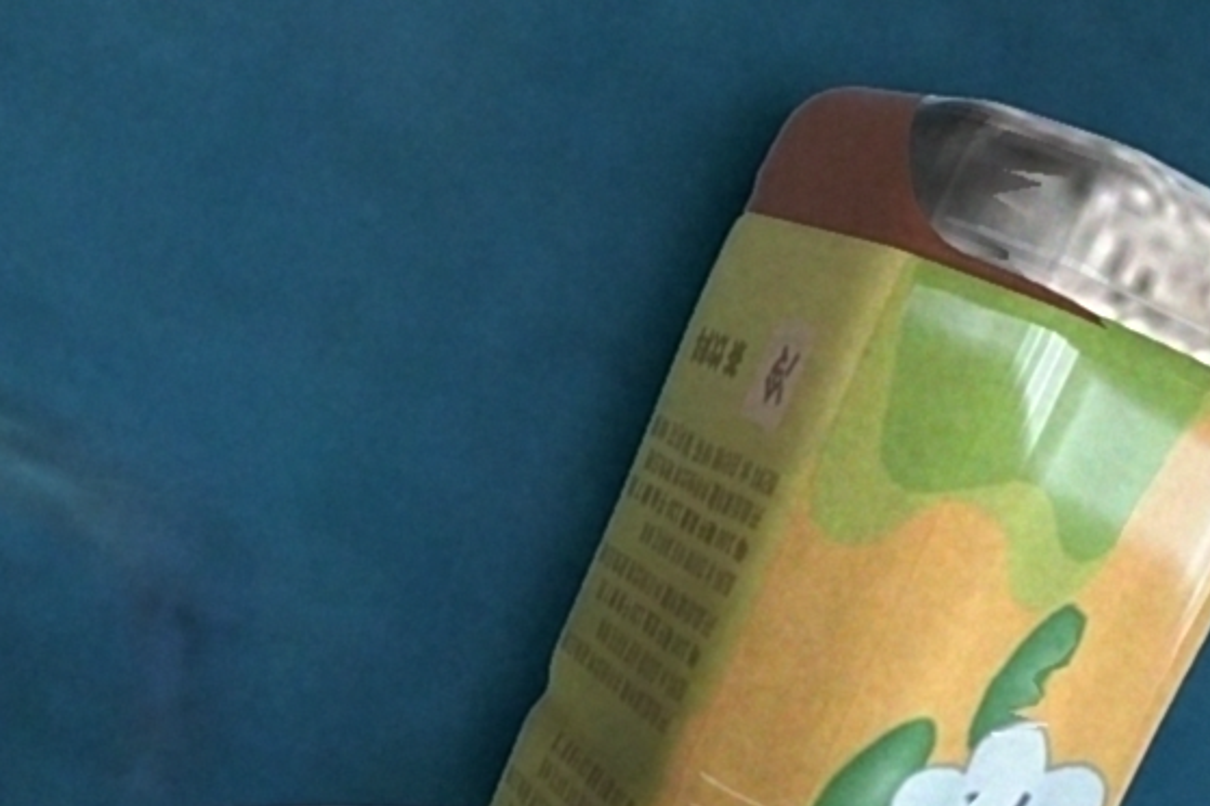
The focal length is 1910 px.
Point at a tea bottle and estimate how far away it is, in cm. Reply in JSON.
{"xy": [964, 360], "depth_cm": 19.4}
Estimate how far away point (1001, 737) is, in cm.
20.5
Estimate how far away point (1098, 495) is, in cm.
19.8
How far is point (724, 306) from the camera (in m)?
0.224
